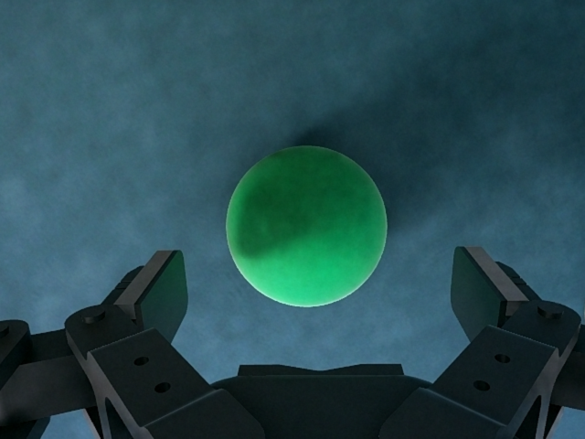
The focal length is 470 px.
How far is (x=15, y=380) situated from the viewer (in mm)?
99

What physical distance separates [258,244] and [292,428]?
0.093m

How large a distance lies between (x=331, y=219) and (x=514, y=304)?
66 mm

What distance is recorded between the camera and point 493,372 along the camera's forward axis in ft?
0.245

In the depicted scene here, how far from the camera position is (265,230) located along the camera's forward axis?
6.30 inches

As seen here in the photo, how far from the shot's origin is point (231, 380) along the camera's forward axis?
8.5 centimetres

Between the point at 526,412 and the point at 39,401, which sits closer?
the point at 526,412

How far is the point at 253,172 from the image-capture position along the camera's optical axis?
0.174 metres

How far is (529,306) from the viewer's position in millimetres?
103

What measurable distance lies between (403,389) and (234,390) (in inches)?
1.16

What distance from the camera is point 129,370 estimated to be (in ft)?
0.258

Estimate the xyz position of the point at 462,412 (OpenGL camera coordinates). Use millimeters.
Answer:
(23, -26, -63)

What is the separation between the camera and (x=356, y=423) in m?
0.073

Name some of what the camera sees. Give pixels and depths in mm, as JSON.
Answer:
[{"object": "green ball", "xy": [289, 216], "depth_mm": 157}]

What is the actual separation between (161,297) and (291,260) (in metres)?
0.048

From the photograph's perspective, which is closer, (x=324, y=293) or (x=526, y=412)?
(x=526, y=412)

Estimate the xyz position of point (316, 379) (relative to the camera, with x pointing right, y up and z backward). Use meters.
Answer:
(0.004, -0.029, -0.084)

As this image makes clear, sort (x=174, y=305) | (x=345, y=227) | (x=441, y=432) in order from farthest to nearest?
1. (x=345, y=227)
2. (x=174, y=305)
3. (x=441, y=432)
